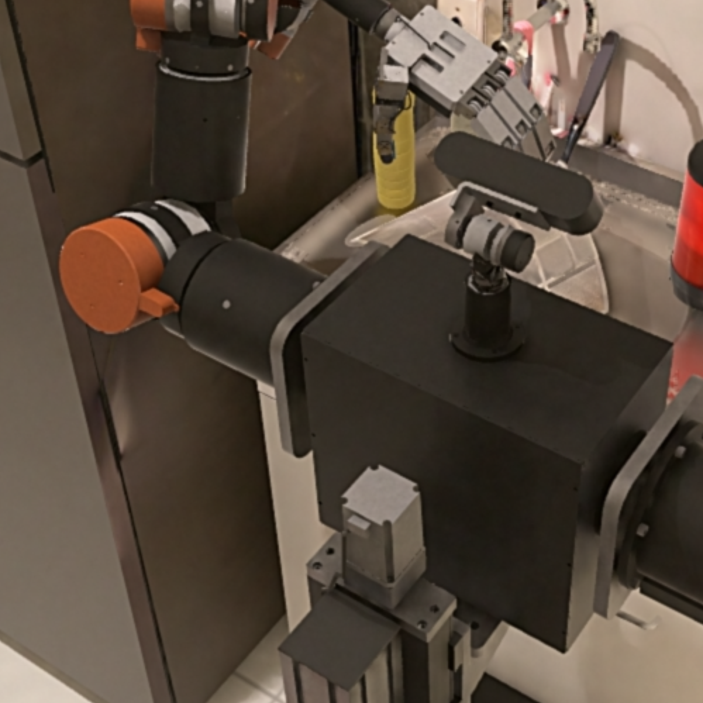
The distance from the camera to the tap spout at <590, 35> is 6 feet.
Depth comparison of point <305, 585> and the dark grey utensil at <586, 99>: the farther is point <305, 585>.
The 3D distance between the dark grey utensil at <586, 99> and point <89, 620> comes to 4 feet.
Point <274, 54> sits 6 feet from the camera.
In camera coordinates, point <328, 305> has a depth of 4 feet.
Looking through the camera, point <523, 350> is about 4 feet away.
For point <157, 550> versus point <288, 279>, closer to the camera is point <288, 279>.
